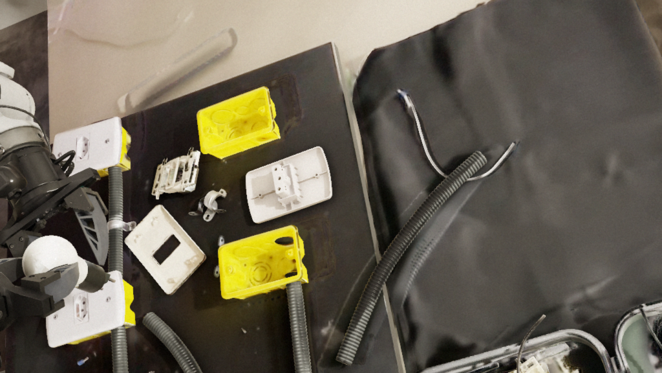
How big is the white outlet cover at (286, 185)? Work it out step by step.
Physical size ≈ 12.1 cm
Edge pixels: (247, 200), (329, 170)
Size in the image = √((329 − 247)² + (200 − 170)²) = 87 px
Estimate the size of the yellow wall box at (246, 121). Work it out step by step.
Physical size ≈ 11.1 cm
Edge pixels: (199, 138), (275, 111)
Size in the image = √((275 − 199)² + (138 − 111)²) = 81 px
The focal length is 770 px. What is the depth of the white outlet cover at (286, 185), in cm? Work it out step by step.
Distance from the camera = focal length × physical size ÷ size in the image = 770 × 12.1 ÷ 87 = 107.1 cm
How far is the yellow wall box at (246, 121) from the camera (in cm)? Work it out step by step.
Distance from the camera = focal length × physical size ÷ size in the image = 770 × 11.1 ÷ 81 = 105.5 cm
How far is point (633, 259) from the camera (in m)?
0.859
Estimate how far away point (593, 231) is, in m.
0.885
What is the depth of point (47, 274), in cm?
78.5
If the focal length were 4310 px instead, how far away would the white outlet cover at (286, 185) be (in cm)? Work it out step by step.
Distance from the camera = focal length × physical size ÷ size in the image = 4310 × 12.1 ÷ 87 = 599.4 cm
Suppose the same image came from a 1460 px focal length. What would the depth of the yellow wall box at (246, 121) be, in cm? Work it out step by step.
Distance from the camera = focal length × physical size ÷ size in the image = 1460 × 11.1 ÷ 81 = 200.1 cm
